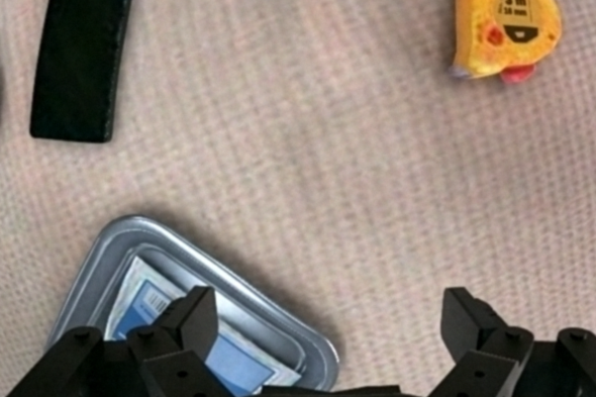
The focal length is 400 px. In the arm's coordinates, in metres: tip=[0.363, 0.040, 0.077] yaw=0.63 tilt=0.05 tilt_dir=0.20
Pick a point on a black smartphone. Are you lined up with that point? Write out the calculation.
Black smartphone: at (88, 79)
Where the gripper would land: (321, 231)
Offset right in the image ≈ -0.160 m
Offset up in the image ≈ 0.100 m
Image right, in the arm's axes = (cos(yaw), sin(yaw)) = (cos(0.63), sin(0.63)) = (0.808, 0.589)
Image up, in the arm's axes = (-sin(yaw), cos(yaw)) = (-0.589, 0.808)
Move = offset right × image right + offset up × image up = -0.160 × (0.808, 0.589) + 0.100 × (-0.589, 0.808) = (-0.188, -0.013) m
Goal = tip + move = (0.363, 0.040) + (-0.188, -0.013) = (0.175, 0.027) m
Distance to move = √((-0.188)² + (-0.013)²) = 0.188 m
Lined up (within 0.02 m)? 0.188 ≥ 0.02, so no
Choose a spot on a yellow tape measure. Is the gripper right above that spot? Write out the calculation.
Yellow tape measure: at (496, 0)
Where the gripper would land: (321, 231)
Offset right in the image ≈ 0.103 m
Offset up in the image ≈ 0.149 m
Image right, in the arm's axes = (cos(yaw), sin(yaw)) = (cos(0.63), sin(0.63)) = (0.808, 0.589)
Image up, in the arm's axes = (-sin(yaw), cos(yaw)) = (-0.589, 0.808)
Move = offset right × image right + offset up × image up = 0.103 × (0.808, 0.589) + 0.149 × (-0.589, 0.808) = (-0.005, 0.181) m
Goal = tip + move = (0.363, 0.040) + (-0.005, 0.181) = (0.358, 0.221) m
Distance to move = √((-0.005)² + 0.181²) = 0.181 m
Lined up (within 0.02 m)? 0.181 ≥ 0.02, so no
